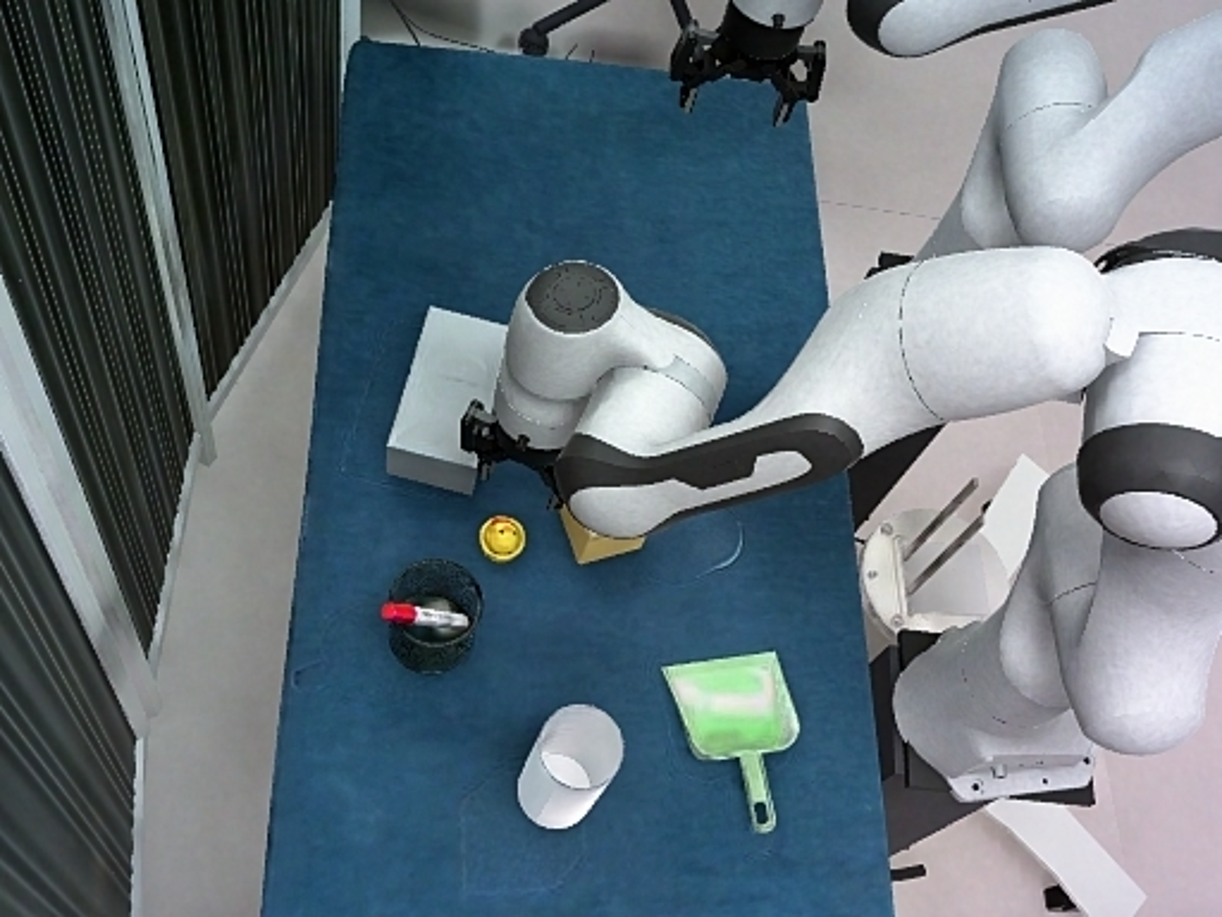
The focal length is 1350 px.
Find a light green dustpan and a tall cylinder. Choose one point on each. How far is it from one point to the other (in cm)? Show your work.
Light green dustpan: pixel (750, 717), depth ≈ 139.2 cm
Tall cylinder: pixel (569, 779), depth ≈ 132.8 cm
Gap across the image ≈ 19.1 cm
Depth gap = 139.2 - 132.8 = 6.4 cm
Total distance = √(gap across the image² + depth gap²) = √(19.1² + 6.4²) = 20.1 cm
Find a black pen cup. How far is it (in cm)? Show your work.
Pixel: (435, 655)
Opposite edges: (436, 558), (436, 672)
Span in the image = 672 - 558 = 114 px
Real span ≈ 11.5 cm
Depth = focal length × real span / span in the image = 1350 × 11.5 / 114 = 136.2 cm
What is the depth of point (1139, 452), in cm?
79.8
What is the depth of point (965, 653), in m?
1.299
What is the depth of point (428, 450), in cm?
139.4
